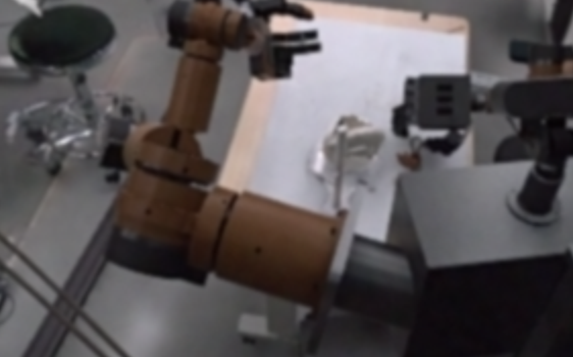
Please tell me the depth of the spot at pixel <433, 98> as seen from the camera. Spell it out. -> five feet
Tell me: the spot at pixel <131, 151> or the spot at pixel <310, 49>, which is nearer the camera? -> the spot at pixel <131, 151>
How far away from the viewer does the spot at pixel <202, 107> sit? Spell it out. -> four feet
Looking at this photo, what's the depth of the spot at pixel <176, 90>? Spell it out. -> four feet
